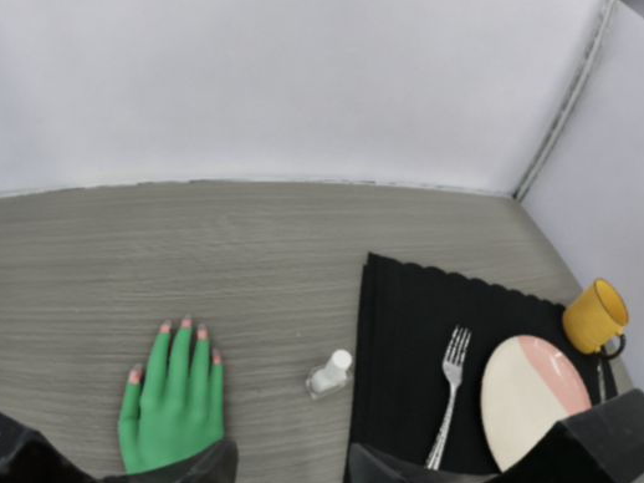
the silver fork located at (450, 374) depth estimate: 30.0 centimeters.
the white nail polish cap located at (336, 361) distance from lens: 23.2 centimeters.
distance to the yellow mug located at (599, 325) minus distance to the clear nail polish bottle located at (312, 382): 7.0 centimeters.
